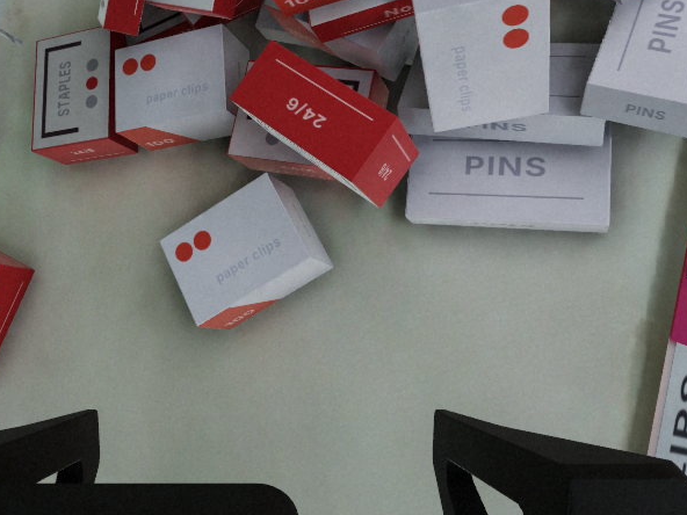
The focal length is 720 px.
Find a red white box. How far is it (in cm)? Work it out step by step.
Position in the image: (344, 114)
Endpoints: (250, 68), (404, 174)
Apparent size = √((404 − 250)² + (174 − 68)²) = 187 px
Physical size ≈ 6.4 cm
Depth = focal length × physical size ÷ apparent size = 720 × 6.4 ÷ 187 = 24.6 cm
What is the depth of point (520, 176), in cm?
25.0
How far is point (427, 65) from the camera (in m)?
0.221
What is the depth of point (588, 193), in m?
0.242
